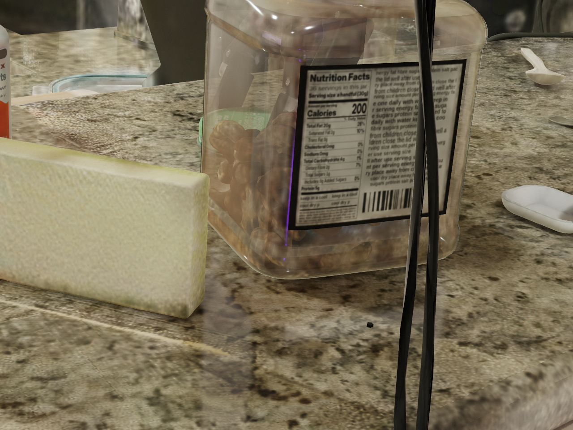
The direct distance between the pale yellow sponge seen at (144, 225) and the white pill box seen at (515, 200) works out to 28 cm.
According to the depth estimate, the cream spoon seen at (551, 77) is 96 cm from the camera.
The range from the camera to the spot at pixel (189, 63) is 105 cm.
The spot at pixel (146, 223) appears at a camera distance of 49 cm.
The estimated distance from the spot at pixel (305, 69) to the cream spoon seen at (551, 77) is 52 cm.
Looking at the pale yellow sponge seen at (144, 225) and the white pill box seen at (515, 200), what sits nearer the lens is the pale yellow sponge.
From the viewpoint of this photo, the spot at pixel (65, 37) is 152 cm away.
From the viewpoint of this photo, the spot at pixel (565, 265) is 59 cm away.
